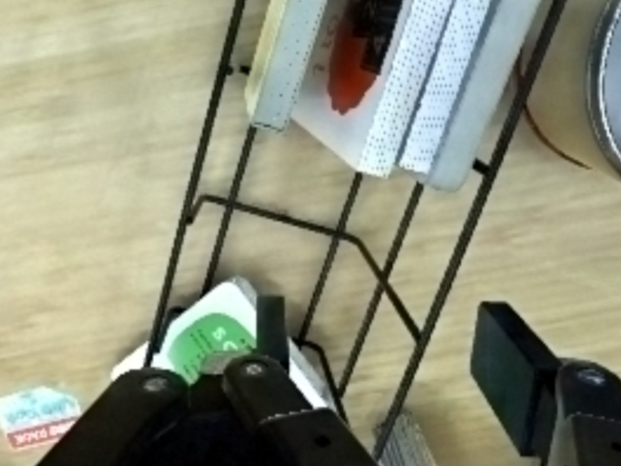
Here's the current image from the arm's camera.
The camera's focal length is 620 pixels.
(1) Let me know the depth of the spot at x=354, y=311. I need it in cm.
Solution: approximately 35.4 centimeters
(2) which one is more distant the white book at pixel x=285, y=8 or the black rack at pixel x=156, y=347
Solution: the black rack
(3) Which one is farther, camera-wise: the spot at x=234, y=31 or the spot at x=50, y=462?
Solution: the spot at x=234, y=31
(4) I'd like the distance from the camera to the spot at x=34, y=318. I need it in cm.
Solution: approximately 33.8 centimeters
